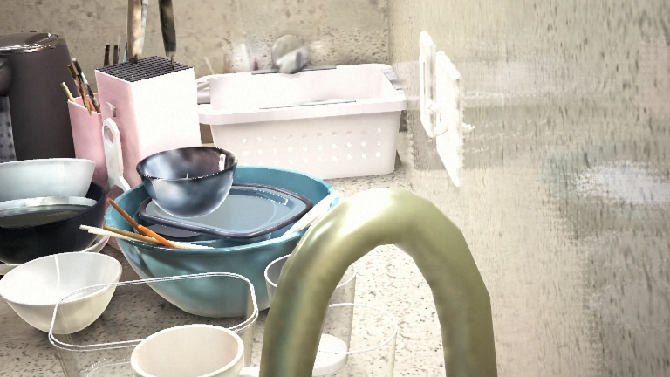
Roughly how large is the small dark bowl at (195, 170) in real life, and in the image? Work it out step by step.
True size ≈ 10.1 cm
Edge pixels: (142, 181), (232, 181)
Size in the image = 232 - 142 = 90 px
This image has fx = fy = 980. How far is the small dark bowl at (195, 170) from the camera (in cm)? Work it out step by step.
Depth = focal length * true size / size in the image = 980 * 10.1 / 90 = 110.0 cm
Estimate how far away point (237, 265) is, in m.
1.003
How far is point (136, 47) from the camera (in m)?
1.224
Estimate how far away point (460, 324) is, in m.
0.448
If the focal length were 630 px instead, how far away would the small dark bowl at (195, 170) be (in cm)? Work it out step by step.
Depth = focal length * true size / size in the image = 630 * 10.1 / 90 = 70.7 cm
